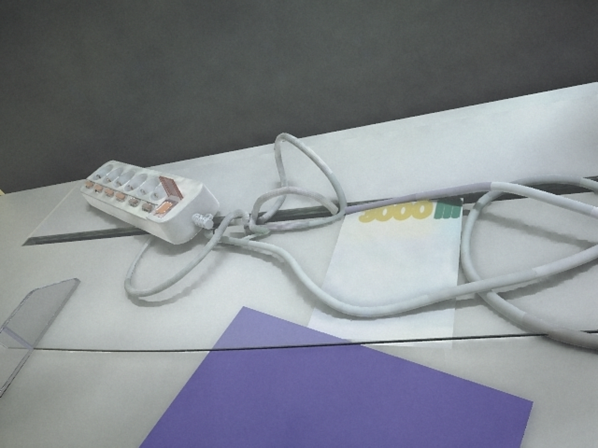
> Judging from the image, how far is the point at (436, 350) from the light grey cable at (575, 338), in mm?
approx. 89 mm
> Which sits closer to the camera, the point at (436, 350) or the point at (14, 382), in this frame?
the point at (436, 350)
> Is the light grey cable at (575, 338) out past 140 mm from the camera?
yes
